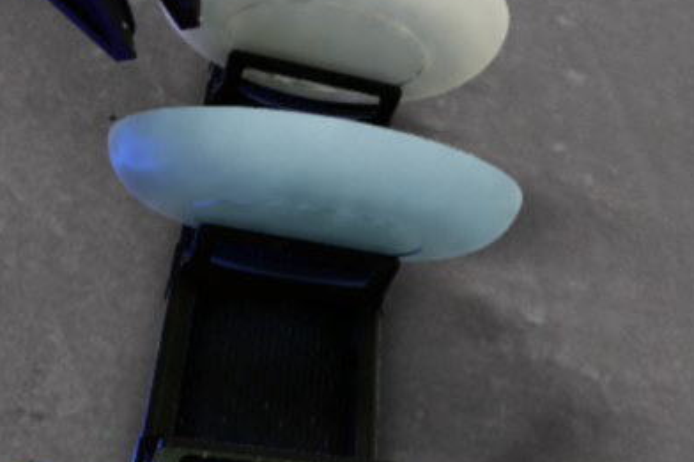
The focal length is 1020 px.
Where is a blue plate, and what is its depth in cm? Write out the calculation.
Pixel: (409, 176)
Opposite edges: (108, 147), (516, 213)
Apparent size = sqrt((516 - 108)^2 + (213 - 147)^2) = 413 px
Real size: about 18.4 cm
Distance from the camera = focal length * real size / apparent size = 1020 * 18.4 / 413 = 45.4 cm
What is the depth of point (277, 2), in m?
0.520
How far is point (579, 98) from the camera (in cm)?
77.3
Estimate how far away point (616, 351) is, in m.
0.627
